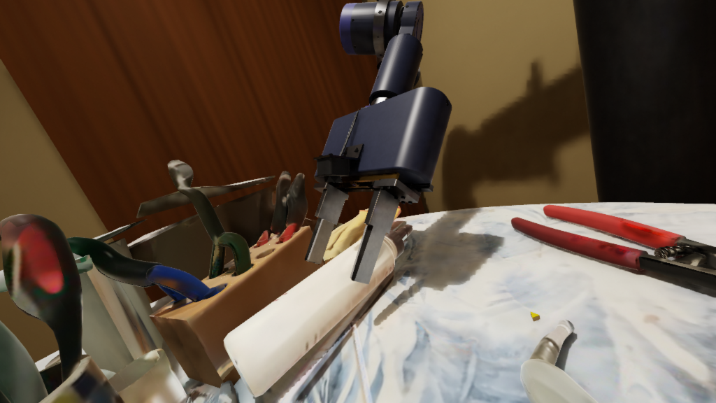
Please identify which of the white bottle at <298, 322> and the surface at <430, 199> is nearest the camera.
Options: the surface at <430, 199> | the white bottle at <298, 322>
the white bottle at <298, 322>
In terms of depth, which comes first from the camera: the red handled pliers at <613, 251> or the glass cutter at <547, 374>?
Options: the red handled pliers | the glass cutter
the glass cutter
How much distance lies between the glass cutter at <547, 374> and the white bottle at <298, 322>, point to point?
Options: 7.9 cm | 15.9 cm | 4.0 cm
15.9 cm
Check which of the surface at <109, 372> and the surface at <525, 171> is farther from the camera.
Options: the surface at <109, 372> | the surface at <525, 171>
the surface at <525, 171>
Which has the larger depth value, the surface at <618, 64> or the surface at <573, 399>?
Options: the surface at <618, 64> | the surface at <573, 399>
the surface at <618, 64>
Is the camera more than 10 cm away from the surface at <711, 8>?
Options: No | Yes
Yes
